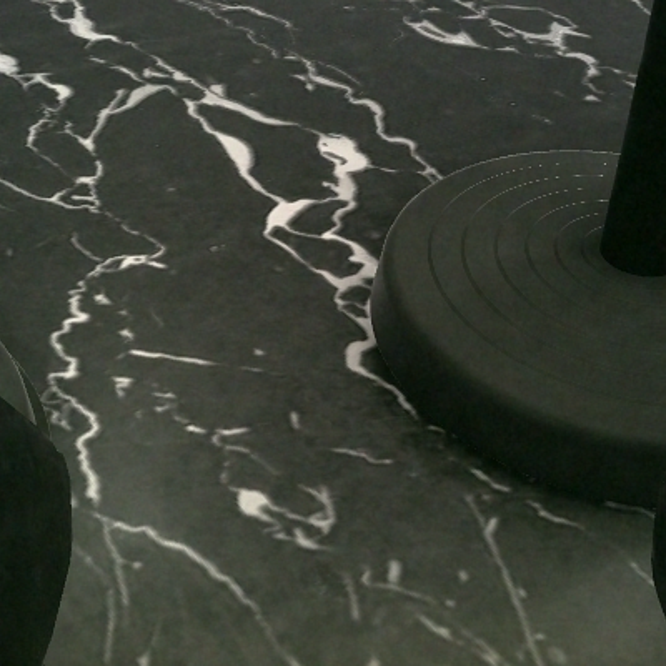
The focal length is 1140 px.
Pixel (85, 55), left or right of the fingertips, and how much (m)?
left 0.072 meters
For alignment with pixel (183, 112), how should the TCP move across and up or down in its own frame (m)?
left 0.039 meters; down 0.030 meters
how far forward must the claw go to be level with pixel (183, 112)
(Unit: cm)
around 23.3 centimeters
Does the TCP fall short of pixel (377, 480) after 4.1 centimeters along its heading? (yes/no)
yes
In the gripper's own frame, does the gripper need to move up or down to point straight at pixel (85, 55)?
down
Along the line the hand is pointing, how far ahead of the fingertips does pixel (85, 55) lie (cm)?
around 26.6 centimeters
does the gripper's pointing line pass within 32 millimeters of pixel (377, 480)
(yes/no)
no
